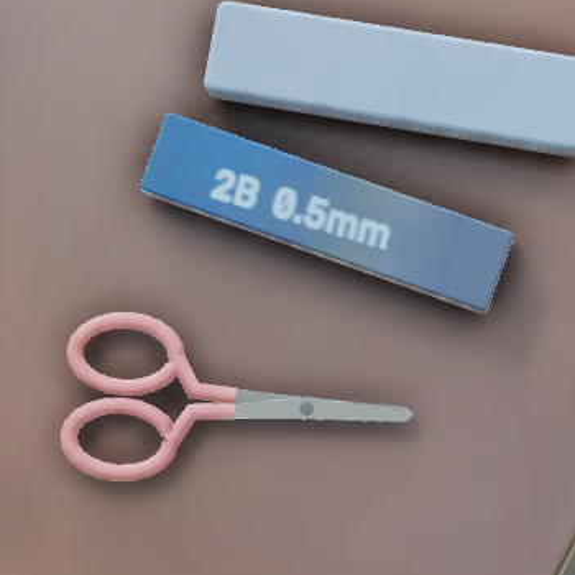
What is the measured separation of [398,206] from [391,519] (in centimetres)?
8.7

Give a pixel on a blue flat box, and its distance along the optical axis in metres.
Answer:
(191,181), 0.581 metres

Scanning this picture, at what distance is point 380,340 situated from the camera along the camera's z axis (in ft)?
1.930

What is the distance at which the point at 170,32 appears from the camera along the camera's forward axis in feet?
1.969

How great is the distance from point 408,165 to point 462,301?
4.5 cm

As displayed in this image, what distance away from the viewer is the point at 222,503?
1.928 ft

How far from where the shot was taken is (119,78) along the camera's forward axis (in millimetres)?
600

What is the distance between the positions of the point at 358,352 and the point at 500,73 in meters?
0.087

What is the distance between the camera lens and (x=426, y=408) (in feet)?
1.921

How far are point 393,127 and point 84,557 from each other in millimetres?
149

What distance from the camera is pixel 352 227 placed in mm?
577

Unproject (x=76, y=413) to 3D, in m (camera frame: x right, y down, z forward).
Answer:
(-0.059, 0.035, 0.588)

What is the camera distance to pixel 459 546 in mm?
582

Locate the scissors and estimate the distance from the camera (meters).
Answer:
[235,398], 0.586 meters

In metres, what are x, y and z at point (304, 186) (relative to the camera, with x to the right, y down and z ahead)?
(0.005, -0.028, 0.579)

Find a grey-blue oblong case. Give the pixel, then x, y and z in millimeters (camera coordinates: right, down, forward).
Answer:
[273,43], at (-4, -68, 583)

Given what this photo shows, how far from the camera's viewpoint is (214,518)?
0.588 metres
